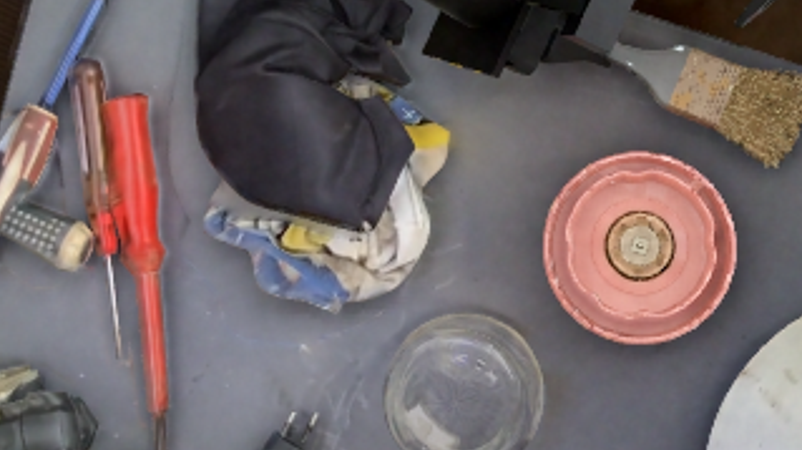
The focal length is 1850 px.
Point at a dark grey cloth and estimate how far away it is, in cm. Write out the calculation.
Position in the image: (302, 13)
Opposite edges: (194, 77), (409, 77)
Size in pixels = 409 − 194 = 215 px
Actual size ≈ 13.1 cm
Distance from the camera = focal length × actual size ÷ size in pixels = 1850 × 13.1 ÷ 215 = 112.7 cm
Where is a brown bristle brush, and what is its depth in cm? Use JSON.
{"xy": [783, 101], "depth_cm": 107.7}
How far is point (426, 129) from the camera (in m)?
1.106
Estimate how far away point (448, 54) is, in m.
1.045
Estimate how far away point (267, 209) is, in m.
1.079
